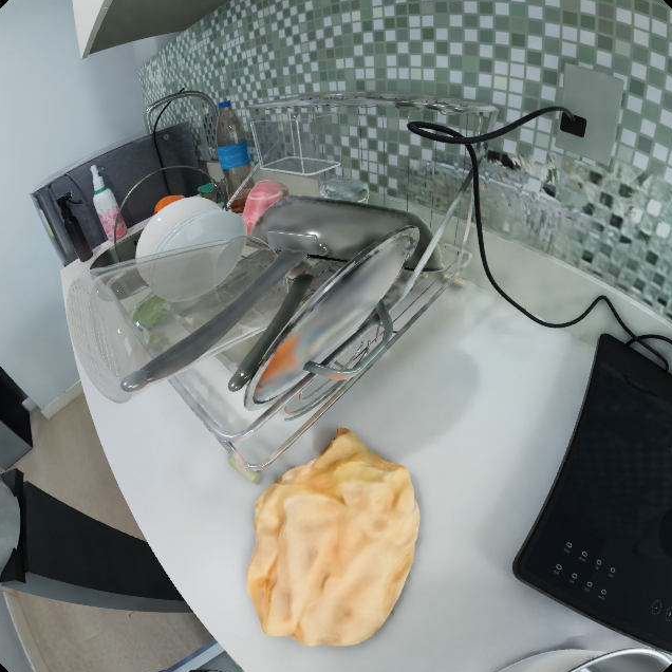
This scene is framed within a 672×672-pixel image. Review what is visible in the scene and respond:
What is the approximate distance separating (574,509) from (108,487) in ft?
5.338

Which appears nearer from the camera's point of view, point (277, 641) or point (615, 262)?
point (277, 641)

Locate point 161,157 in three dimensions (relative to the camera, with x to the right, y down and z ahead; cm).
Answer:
(-55.9, -56.9, 82.0)

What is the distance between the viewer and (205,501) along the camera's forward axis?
28.6 centimetres

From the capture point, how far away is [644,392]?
279 mm

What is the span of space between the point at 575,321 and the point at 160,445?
0.554m

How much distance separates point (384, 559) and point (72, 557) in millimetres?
471

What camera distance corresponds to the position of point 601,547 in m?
0.177

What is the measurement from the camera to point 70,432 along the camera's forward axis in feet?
4.262

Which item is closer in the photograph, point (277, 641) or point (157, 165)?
point (277, 641)

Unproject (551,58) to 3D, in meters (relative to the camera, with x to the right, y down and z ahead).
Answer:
(0.256, -0.330, 0.221)

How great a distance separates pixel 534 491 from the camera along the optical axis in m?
0.263

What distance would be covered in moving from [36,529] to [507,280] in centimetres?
79.5

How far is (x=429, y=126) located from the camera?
8.43 inches

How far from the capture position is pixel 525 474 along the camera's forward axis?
27.8 cm

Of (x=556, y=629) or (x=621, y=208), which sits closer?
(x=556, y=629)

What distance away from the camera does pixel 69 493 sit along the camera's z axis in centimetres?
105.3
